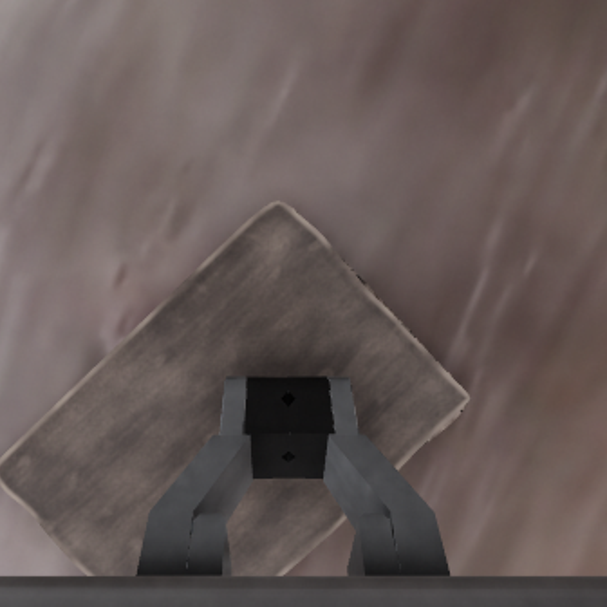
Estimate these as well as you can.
point (373, 134) left/right from fingers (centimeters):
2.3 to the right
fingertips → point (385, 35) (centimeters):
9.4
axial distance tip to point (373, 134) (centimeters):
4.7
